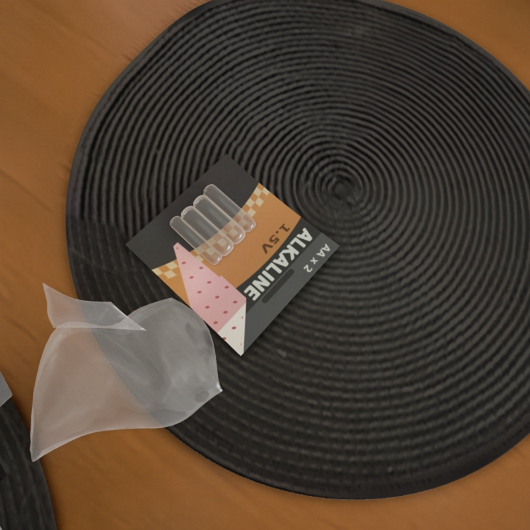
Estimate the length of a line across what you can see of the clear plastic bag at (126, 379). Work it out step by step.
True size ≈ 10.9 cm
Edge pixels: (37, 372), (221, 388)
Size in pixels = √((221 - 37)² + (388 - 372)²) = 185 px
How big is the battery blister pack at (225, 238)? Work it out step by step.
True size ≈ 10.7 cm
Edge pixels: (179, 195), (290, 300)
Size in pixels = √((290 - 179)² + (300 - 195)²) = 153 px
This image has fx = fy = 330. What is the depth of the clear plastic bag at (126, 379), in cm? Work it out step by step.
Distance from the camera = focal length · true size / size in pixels = 330 · 10.9 / 185 = 19.4 cm
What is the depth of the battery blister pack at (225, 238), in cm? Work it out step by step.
Distance from the camera = focal length · true size / size in pixels = 330 · 10.7 / 153 = 23.1 cm
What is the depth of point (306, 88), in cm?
26.3
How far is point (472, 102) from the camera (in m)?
0.27
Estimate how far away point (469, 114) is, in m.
0.27
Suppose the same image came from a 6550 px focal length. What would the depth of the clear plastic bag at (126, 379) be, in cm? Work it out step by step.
Distance from the camera = focal length · true size / size in pixels = 6550 · 10.9 / 185 = 385.9 cm
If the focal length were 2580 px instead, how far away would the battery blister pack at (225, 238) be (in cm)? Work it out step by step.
Distance from the camera = focal length · true size / size in pixels = 2580 · 10.7 / 153 = 180.4 cm
